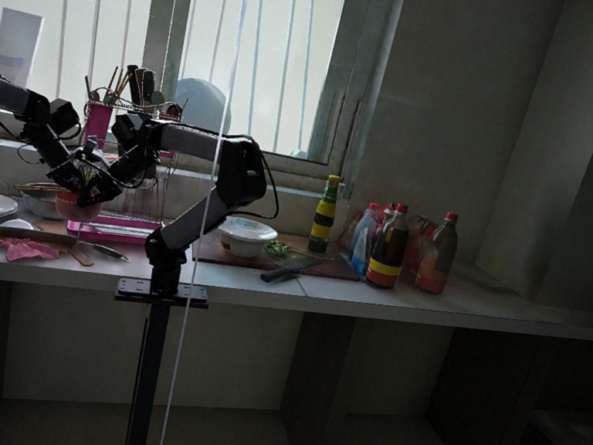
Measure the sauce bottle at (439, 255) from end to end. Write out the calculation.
Actual size ≈ 27.1 cm
Endpoints: (427, 293), (453, 212)
Apparent size = √((453 − 427)² + (293 − 212)²) = 85 px
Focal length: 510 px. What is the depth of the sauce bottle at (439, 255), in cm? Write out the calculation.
Depth = focal length × actual size ÷ apparent size = 510 × 27.1 ÷ 85 = 162.6 cm
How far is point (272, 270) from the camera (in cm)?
145.7
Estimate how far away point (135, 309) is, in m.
1.840
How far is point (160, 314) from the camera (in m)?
1.190
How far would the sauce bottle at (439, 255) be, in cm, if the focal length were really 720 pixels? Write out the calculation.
Depth = focal length × actual size ÷ apparent size = 720 × 27.1 ÷ 85 = 229.6 cm
